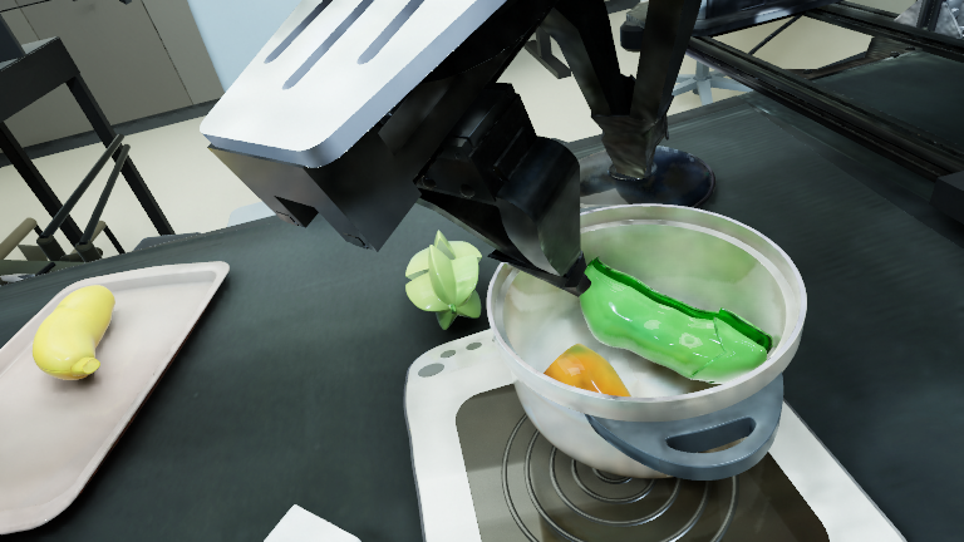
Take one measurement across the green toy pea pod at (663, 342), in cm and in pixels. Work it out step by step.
Physical size ~ 2.4 cm
Endpoints: (655, 362), (677, 311)
Size in pixels = sqrt((677 - 655)**2 + (362 - 311)**2) = 56 px
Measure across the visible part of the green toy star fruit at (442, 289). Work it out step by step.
Physical size ~ 4.7 cm
Endpoints: (440, 250), (445, 329)
Size in pixels = sqrt((445 - 440)**2 + (329 - 250)**2) = 79 px
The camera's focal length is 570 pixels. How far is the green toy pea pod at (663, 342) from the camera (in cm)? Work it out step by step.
Depth = focal length * physical size / size in pixels = 570 * 2.4 / 56 = 24.4 cm
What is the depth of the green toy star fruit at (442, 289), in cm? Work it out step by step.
Depth = focal length * physical size / size in pixels = 570 * 4.7 / 79 = 33.9 cm
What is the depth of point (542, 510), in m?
0.22
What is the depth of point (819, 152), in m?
0.44
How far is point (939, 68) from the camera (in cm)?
51.9
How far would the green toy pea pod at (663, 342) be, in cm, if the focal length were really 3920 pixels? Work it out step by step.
Depth = focal length * physical size / size in pixels = 3920 * 2.4 / 56 = 168.0 cm
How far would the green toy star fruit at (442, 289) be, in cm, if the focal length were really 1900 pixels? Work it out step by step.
Depth = focal length * physical size / size in pixels = 1900 * 4.7 / 79 = 113.0 cm
